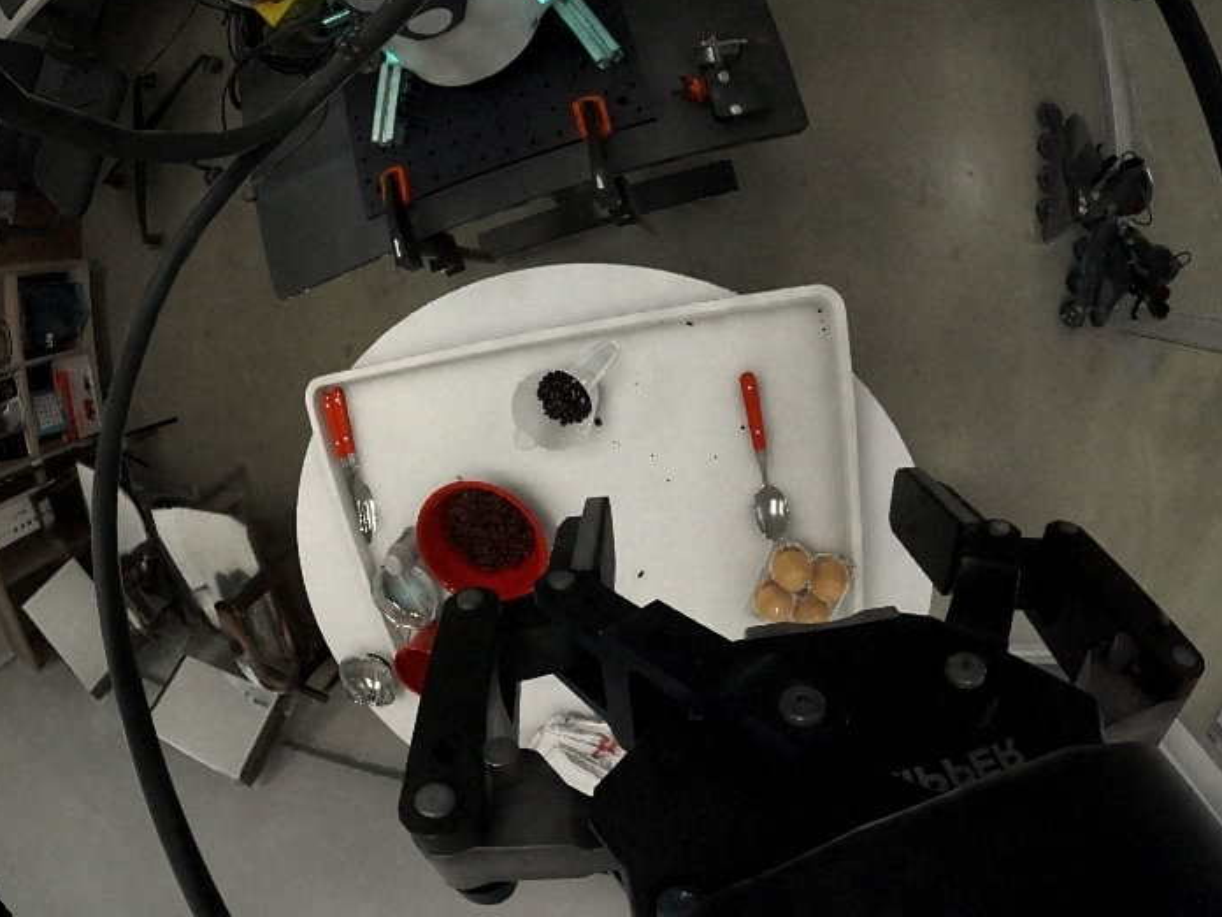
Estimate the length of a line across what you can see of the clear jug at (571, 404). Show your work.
Actual size ~ 7.9 cm
Opposite edges: (555, 365), (585, 437)
Apparent size = sqrt((585 - 555)**2 + (437 - 365)**2) = 78 px
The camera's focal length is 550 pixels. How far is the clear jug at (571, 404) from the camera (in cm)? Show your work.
Depth = focal length * actual size / apparent size = 550 * 7.9 / 78 = 55.7 cm
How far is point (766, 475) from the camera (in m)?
0.606
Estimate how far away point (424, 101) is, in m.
0.461
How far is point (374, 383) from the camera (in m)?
0.629
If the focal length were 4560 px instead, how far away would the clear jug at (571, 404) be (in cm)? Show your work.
Depth = focal length * actual size / apparent size = 4560 * 7.9 / 78 = 461.8 cm
